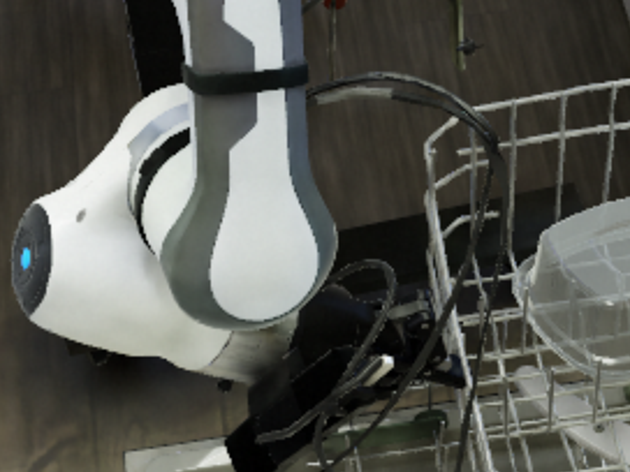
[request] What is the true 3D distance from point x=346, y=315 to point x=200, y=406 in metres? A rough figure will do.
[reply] The distance is about 0.9 metres.
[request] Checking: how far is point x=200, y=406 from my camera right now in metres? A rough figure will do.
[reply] Point x=200, y=406 sits about 2.0 metres away.
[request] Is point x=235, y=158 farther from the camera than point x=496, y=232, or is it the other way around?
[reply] Point x=496, y=232 lies farther out.
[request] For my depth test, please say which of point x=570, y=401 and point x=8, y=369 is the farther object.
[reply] The more distant is point x=8, y=369.
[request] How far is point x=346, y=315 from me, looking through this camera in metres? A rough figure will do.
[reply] Around 1.1 metres.
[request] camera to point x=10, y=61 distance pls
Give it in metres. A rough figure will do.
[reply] 2.3 metres, roughly.
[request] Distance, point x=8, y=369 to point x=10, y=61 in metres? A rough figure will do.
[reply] About 0.5 metres.
